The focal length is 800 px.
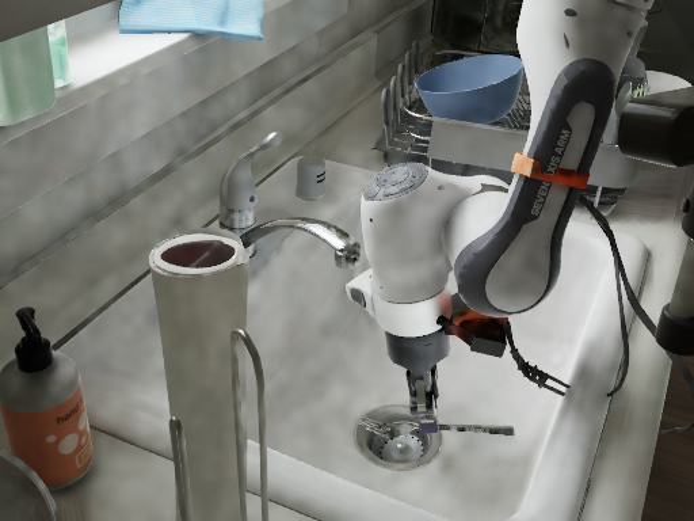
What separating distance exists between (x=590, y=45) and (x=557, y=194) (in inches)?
5.27

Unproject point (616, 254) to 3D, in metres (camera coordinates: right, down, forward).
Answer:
(0.264, -0.006, 0.787)

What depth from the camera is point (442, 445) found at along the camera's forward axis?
1.041 meters

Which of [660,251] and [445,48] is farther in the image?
[445,48]

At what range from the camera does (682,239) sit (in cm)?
113.7

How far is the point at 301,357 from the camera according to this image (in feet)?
3.668

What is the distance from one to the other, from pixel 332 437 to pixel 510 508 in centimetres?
24.1

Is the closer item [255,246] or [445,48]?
[255,246]

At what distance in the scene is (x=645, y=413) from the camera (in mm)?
834

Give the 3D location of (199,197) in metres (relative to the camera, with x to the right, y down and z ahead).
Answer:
(-0.204, -0.088, 1.113)

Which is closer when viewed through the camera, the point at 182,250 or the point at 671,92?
the point at 671,92

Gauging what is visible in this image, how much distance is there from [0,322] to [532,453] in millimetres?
642

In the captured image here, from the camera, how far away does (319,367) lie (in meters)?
1.136

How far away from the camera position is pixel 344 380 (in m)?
1.130

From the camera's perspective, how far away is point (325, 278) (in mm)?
1148

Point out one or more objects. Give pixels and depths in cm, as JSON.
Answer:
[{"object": "air gap cap", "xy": [312, 183], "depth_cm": 114.6}, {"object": "blue bowl", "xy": [462, 83], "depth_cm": 132.1}, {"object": "fork", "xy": [405, 429], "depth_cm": 101.9}, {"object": "faucet spout", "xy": [315, 227], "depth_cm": 81.2}]

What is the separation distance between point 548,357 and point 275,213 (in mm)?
449

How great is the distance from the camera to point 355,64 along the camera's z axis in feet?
4.904
